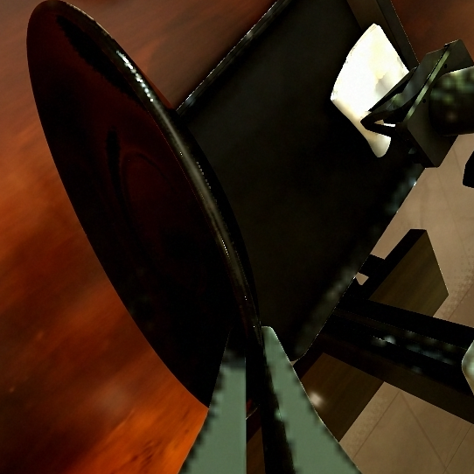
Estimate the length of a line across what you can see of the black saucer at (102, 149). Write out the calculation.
Physical size ≈ 12.2 cm
Edges: (48, 0), (254, 411)
Apparent size = √((254 - 48)² + (411 - 0)²) = 460 px
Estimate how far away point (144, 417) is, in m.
0.365
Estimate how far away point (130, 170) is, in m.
0.145
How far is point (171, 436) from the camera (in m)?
0.383
